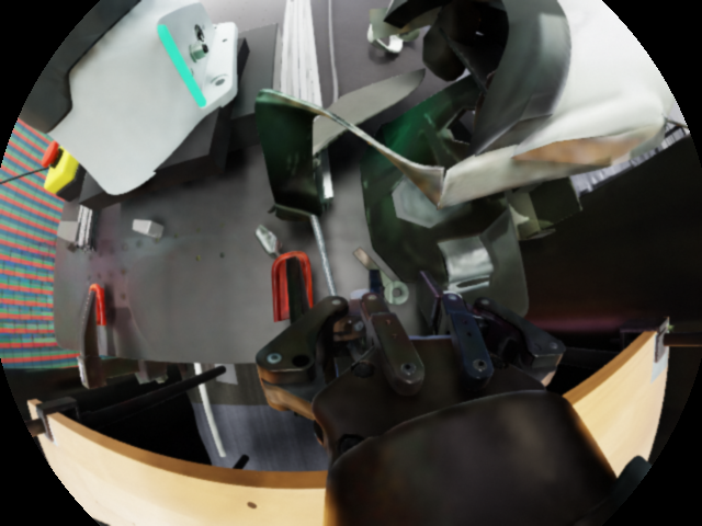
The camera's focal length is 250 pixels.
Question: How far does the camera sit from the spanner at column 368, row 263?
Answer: about 18.7 centimeters

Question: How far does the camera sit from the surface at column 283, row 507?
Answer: about 13.4 centimeters

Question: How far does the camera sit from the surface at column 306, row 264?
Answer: about 16.5 centimeters

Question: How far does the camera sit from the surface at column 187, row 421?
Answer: about 68.9 centimeters

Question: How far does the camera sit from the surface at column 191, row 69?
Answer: about 11.8 centimeters

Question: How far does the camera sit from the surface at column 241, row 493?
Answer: about 13.5 centimeters

